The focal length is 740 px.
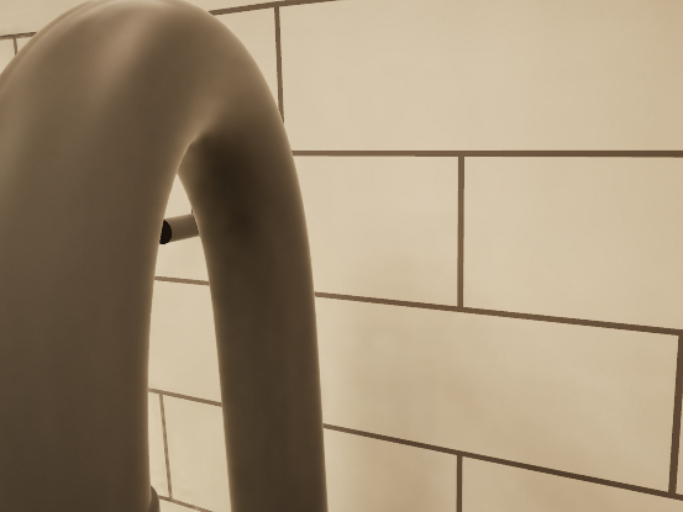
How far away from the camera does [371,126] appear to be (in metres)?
0.182

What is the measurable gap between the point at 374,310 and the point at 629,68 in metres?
0.083

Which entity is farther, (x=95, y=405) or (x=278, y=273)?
(x=278, y=273)

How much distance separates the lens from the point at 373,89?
0.591ft

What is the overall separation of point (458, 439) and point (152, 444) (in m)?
0.107

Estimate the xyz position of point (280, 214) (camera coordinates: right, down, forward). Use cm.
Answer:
(-1.2, -0.9, 15.3)

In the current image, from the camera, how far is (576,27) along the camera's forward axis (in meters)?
0.155

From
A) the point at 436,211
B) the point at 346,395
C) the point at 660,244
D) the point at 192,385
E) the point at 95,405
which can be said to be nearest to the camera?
the point at 95,405

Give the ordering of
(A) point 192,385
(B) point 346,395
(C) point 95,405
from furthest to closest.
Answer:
(A) point 192,385 > (B) point 346,395 > (C) point 95,405

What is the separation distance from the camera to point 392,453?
0.640 feet

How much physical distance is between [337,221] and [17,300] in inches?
4.88

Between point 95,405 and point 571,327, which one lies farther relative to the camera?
point 571,327

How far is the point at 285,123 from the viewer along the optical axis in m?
0.194

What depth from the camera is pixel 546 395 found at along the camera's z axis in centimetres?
17.1

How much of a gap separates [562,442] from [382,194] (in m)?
0.073

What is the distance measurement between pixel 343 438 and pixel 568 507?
6.1 centimetres

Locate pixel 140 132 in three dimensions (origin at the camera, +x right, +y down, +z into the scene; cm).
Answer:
(-2.3, -1.4, 8.5)

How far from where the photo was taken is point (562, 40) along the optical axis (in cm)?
15.7

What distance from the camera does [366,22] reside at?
17.8cm

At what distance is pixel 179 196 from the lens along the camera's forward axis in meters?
0.216

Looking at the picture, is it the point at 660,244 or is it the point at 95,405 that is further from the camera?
the point at 660,244

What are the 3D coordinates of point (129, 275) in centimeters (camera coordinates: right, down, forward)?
(-2.3, 0.2, 7.9)
